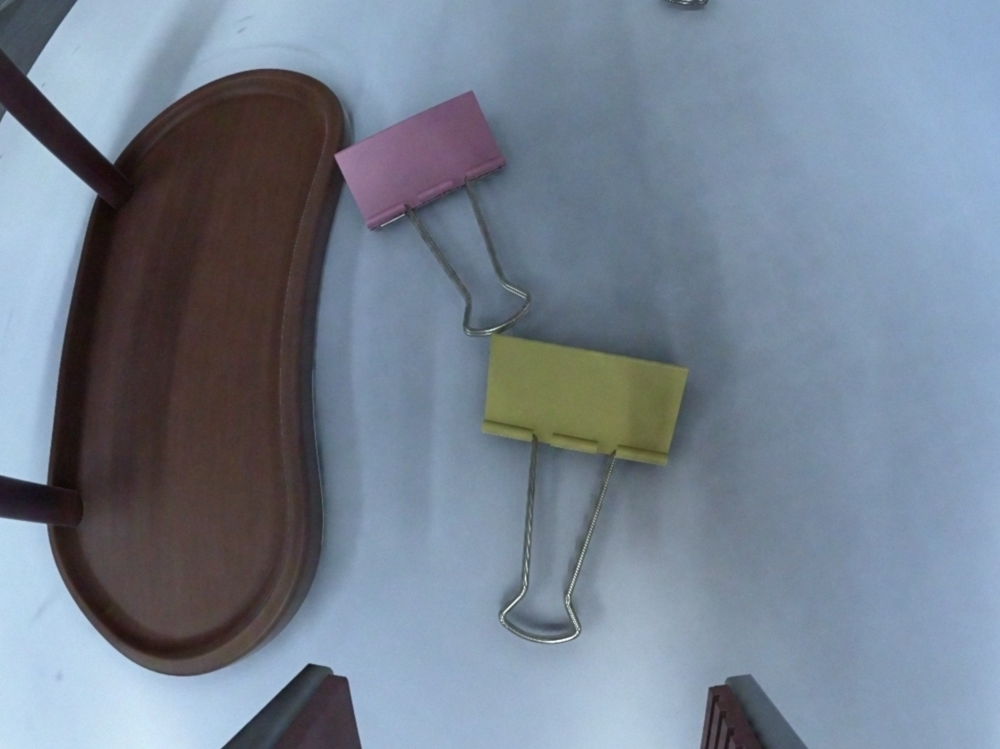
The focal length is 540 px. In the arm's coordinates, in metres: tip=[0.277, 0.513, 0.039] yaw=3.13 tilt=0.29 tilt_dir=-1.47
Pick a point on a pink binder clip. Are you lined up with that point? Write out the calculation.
Pink binder clip: pixel (435, 160)
Where the gripper would land: (550, 639)
Offset right in the image ≈ -0.039 m
Offset up in the image ≈ 0.144 m
Image right, in the arm's axes = (cos(yaw), sin(yaw)) = (cos(3.13), sin(3.13)) = (-1.000, 0.012)
Image up, in the arm's axes = (-sin(yaw), cos(yaw)) = (-0.012, -1.000)
Move = offset right × image right + offset up × image up = -0.039 × (-1.000, 0.012) + 0.144 × (-0.012, -1.000) = (0.037, -0.144) m
New position = tip + move = (0.277, 0.513) + (0.037, -0.144) = (0.314, 0.369) m
Length of the move = √(0.037² + (-0.144)²) = 0.149 m
Lined up (within 0.02 m)? 0.149 ≥ 0.02, so no
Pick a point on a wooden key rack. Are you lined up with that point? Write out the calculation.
Wooden key rack: pixel (177, 583)
Where the gripper would land: (550, 639)
Offset right in the image ≈ -0.121 m
Offset up in the image ≈ 0.003 m
Image right, in the arm's axes = (cos(yaw), sin(yaw)) = (cos(3.13), sin(3.13)) = (-1.000, 0.012)
Image up, in the arm's axes = (-sin(yaw), cos(yaw)) = (-0.012, -1.000)
Move = offset right × image right + offset up × image up = -0.121 × (-1.000, 0.012) + 0.003 × (-0.012, -1.000) = (0.121, -0.004) m
New position = tip + move = (0.277, 0.513) + (0.121, -0.004) = (0.398, 0.509) m
Length of the move = √(0.121² + (-0.004)²) = 0.121 m
Lined up (within 0.02 m)? 0.121 ≥ 0.02, so no
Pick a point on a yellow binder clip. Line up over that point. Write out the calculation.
Yellow binder clip: pixel (529, 379)
Where the gripper would land: (550, 639)
Offset right in the image ≈ -0.005 m
Offset up in the image ≈ 0.069 m
Image right, in the arm's axes = (cos(yaw), sin(yaw)) = (cos(3.13), sin(3.13)) = (-1.000, 0.012)
Image up, in the arm's axes = (-sin(yaw), cos(yaw)) = (-0.012, -1.000)
Move = offset right × image right + offset up × image up = -0.005 × (-1.000, 0.012) + 0.069 × (-0.012, -1.000) = (0.004, -0.069) m
New position = tip + move = (0.277, 0.513) + (0.004, -0.069) = (0.281, 0.444) m
Length of the move = √(0.004² + (-0.069)²) = 0.069 m
Lined up to begin with (within 0.02 m)? 0.069 ≥ 0.02, so no
